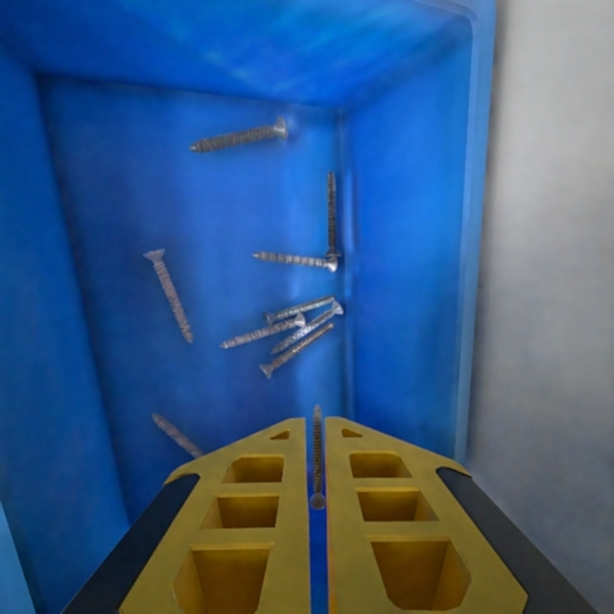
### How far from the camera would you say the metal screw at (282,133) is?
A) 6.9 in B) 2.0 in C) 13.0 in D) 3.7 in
D) 3.7 in

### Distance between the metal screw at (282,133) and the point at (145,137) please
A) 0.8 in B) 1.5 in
B) 1.5 in

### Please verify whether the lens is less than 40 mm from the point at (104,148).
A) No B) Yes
A) No

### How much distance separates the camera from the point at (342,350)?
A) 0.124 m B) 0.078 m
A) 0.124 m

